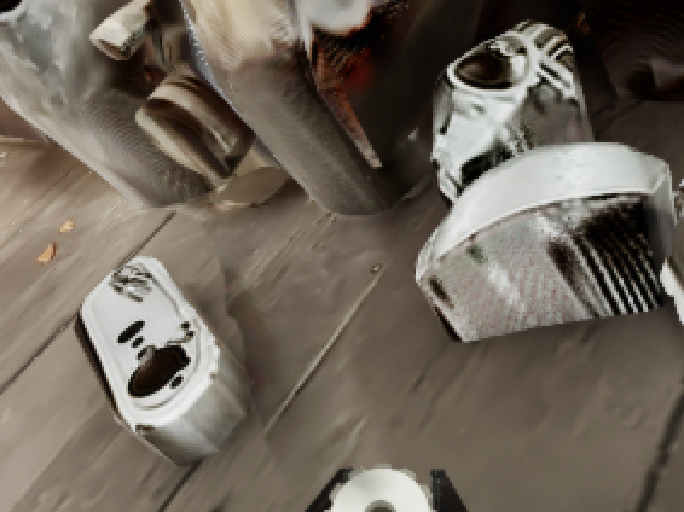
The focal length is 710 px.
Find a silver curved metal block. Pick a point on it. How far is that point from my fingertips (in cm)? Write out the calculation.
Where the fingertips would meet: pixel (393, 477), depth ≈ 13.9 cm
Silver curved metal block: pixel (598, 230), depth ≈ 22.8 cm
Forward = object depth - fingertip depth = 22.8 - 13.9 = 8.9 cm
Right of the fingertips ≈ 6.2 cm
Down from the fingertips ≈ -5.3 cm
Total distance = √(forward² + right² + down²) = √(8.9² + 6.2² + (-5.3)²) = 12.1 cm
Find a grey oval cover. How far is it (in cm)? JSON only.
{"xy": [143, 336], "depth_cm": 31.9}
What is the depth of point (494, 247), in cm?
24.0
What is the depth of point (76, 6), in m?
0.385
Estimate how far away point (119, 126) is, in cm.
41.4
